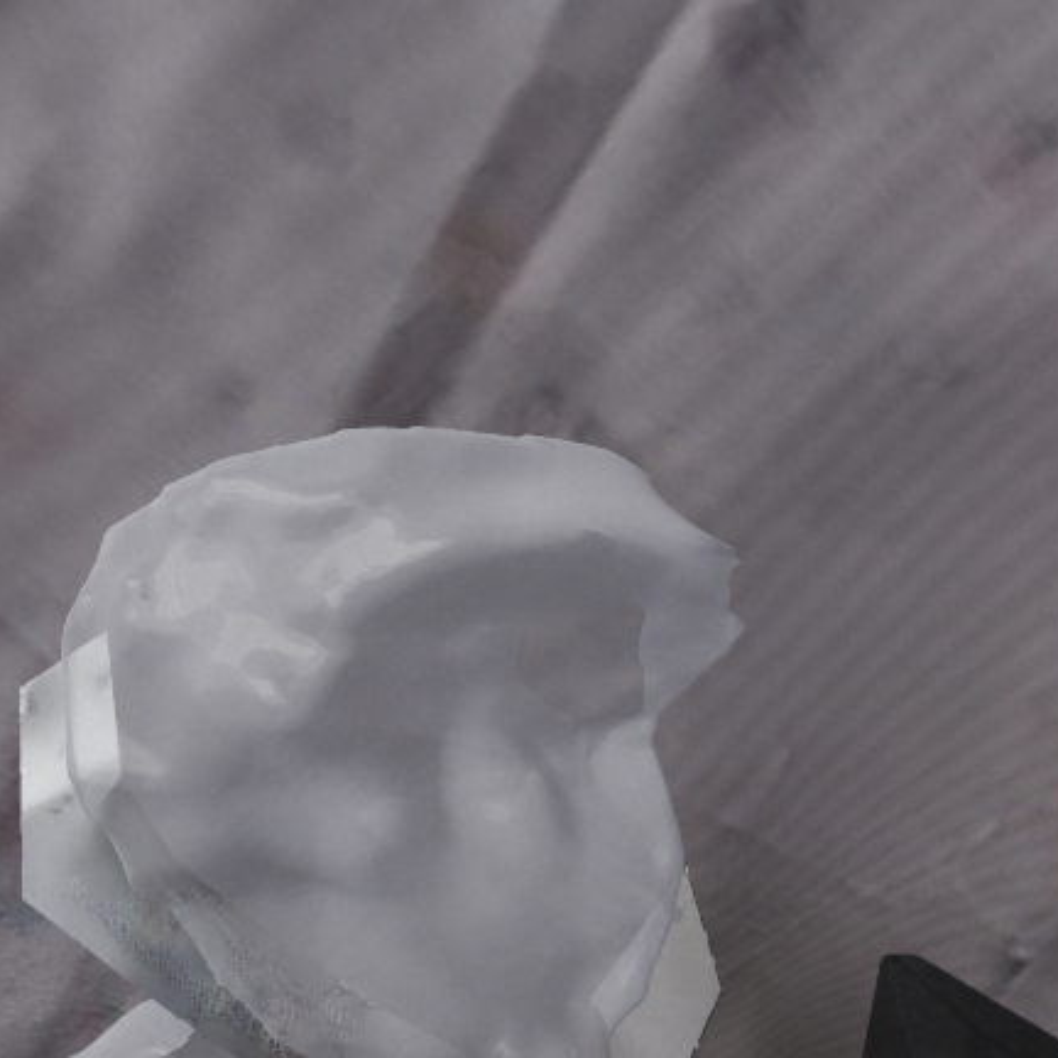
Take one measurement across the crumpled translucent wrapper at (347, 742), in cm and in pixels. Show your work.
True span ≈ 6.7 cm
Edges: (19, 742), (653, 742)
Apparent span = 653 - 19 = 634 px
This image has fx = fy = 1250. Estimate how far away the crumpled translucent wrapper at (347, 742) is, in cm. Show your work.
Distance from the camera = focal length * true span / apparent span = 1250 * 6.7 / 634 = 13.2 cm
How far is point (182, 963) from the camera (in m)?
0.122
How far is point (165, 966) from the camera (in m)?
0.121
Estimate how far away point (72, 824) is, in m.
0.120
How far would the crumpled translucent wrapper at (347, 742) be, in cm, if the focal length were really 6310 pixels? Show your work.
Distance from the camera = focal length * true span / apparent span = 6310 * 6.7 / 634 = 66.7 cm
